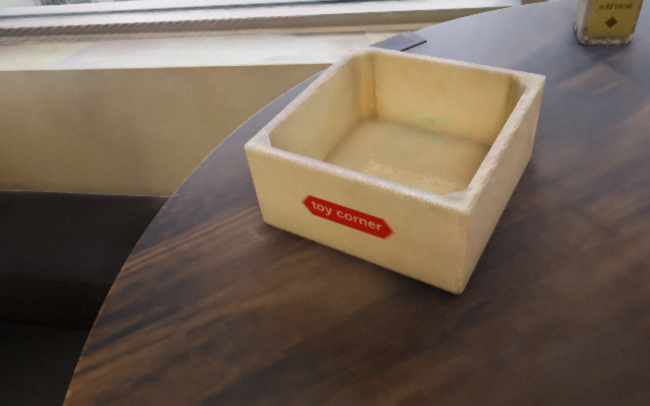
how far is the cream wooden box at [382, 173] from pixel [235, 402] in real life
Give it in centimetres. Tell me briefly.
Straight line: 17.3 cm.
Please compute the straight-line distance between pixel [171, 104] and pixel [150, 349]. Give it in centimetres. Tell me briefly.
Somewhere around 84.3 cm.
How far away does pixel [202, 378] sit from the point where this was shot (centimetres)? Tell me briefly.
The depth is 26.1 cm.
